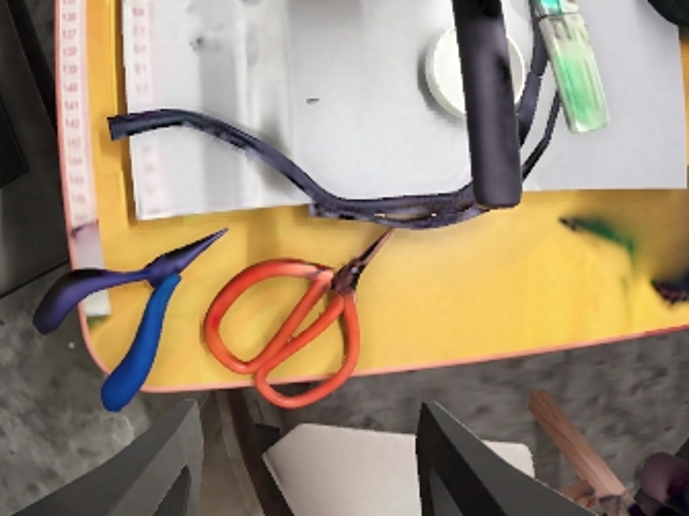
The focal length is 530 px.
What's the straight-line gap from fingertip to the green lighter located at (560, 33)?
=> 247 mm
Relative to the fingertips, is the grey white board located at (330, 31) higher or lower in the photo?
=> Higher
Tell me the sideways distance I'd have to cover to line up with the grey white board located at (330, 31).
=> 9 mm right
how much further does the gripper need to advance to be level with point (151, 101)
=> 164 mm
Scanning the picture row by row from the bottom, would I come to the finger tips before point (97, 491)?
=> No
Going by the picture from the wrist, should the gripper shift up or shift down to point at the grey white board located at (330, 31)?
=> Up
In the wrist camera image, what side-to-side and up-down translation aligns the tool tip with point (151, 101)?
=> 78 mm left; 49 mm up
